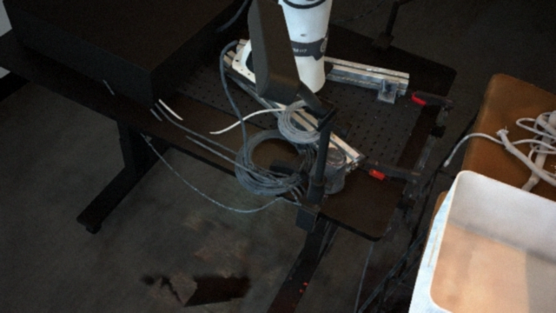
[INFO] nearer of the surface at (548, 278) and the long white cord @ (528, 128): the surface at (548, 278)
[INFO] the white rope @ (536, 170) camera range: 1.18 metres
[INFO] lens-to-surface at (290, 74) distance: 0.48 metres
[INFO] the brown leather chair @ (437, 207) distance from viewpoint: 1.12 metres
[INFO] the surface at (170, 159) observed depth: 2.07 metres
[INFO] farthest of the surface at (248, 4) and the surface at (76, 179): the surface at (76, 179)
